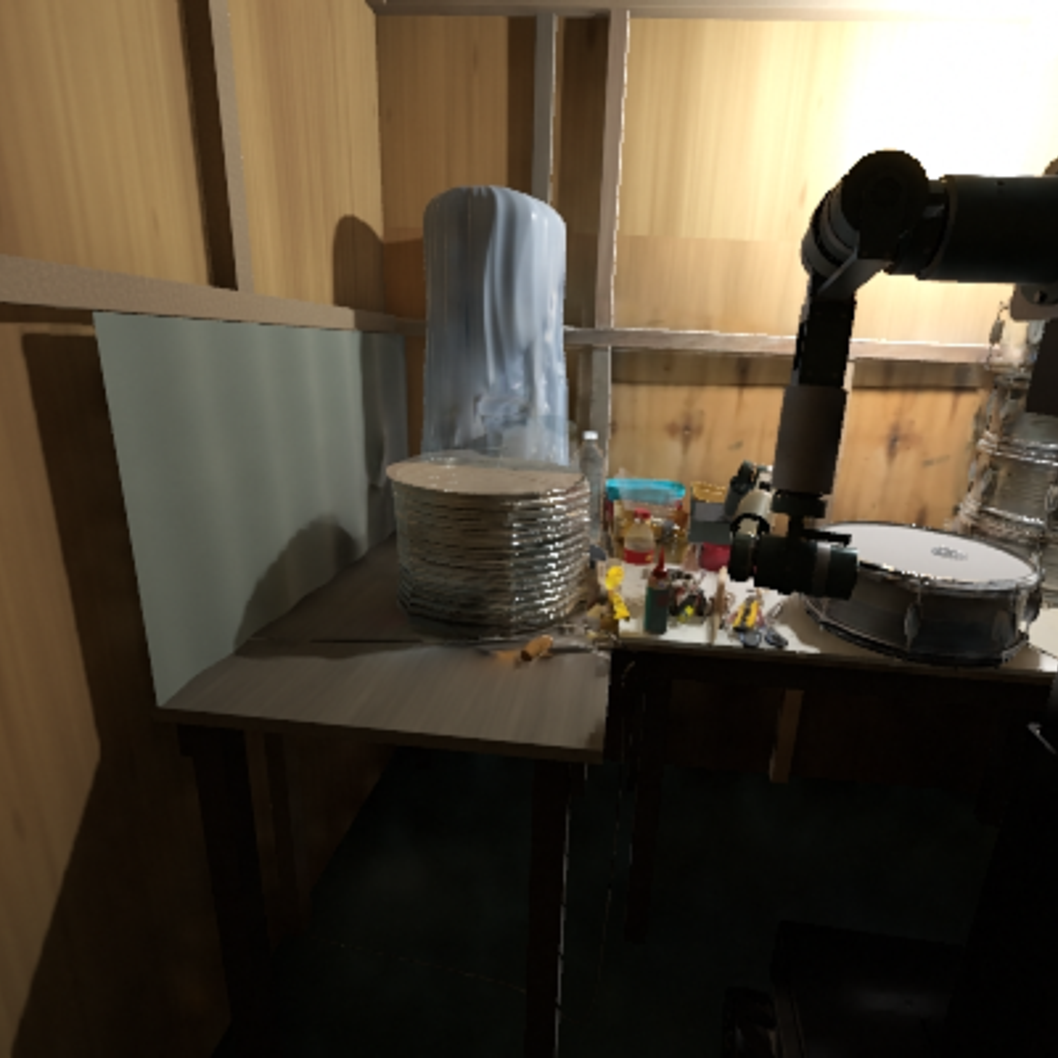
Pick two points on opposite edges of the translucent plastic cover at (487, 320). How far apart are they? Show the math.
True size ≈ 30.9 cm
Edges: (425, 320), (562, 320)
Size in pixels = 562 − 425 = 137 px
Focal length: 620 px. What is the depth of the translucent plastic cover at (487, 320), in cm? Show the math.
Distance from the camera = focal length × true size ÷ size in pixels = 620 × 30.9 ÷ 137 = 139.8 cm
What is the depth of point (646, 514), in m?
1.156
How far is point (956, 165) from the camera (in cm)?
143.3
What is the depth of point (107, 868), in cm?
83.5
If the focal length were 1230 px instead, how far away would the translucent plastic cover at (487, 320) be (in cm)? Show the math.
Distance from the camera = focal length × true size ÷ size in pixels = 1230 × 30.9 ÷ 137 = 277.4 cm
